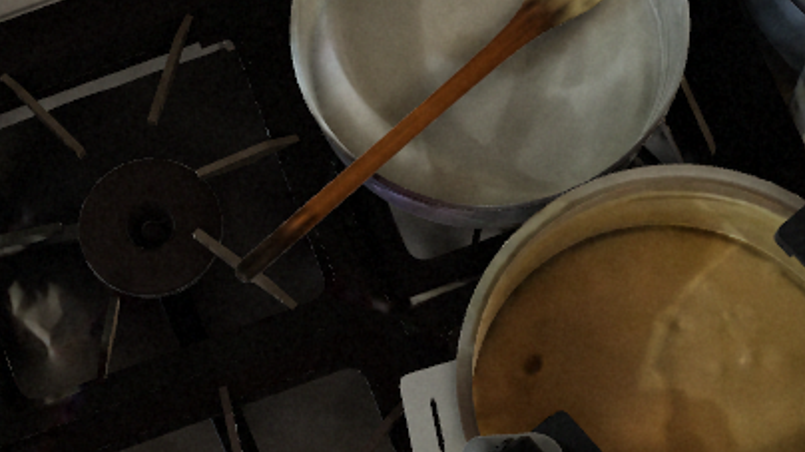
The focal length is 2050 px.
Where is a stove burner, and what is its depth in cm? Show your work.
Location: (144, 265)
Edges: (78, 228), (222, 228)
Span in pixels = 222 - 78 = 144 px
Actual span ≈ 11.8 cm
Distance from the camera = focal length · actual span / span in pixels = 2050 · 11.8 / 144 = 168.0 cm
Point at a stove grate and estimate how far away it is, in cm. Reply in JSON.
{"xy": [98, 399], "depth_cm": 159.6}
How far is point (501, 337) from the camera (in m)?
1.503
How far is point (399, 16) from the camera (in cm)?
163.8
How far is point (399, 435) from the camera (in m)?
1.568
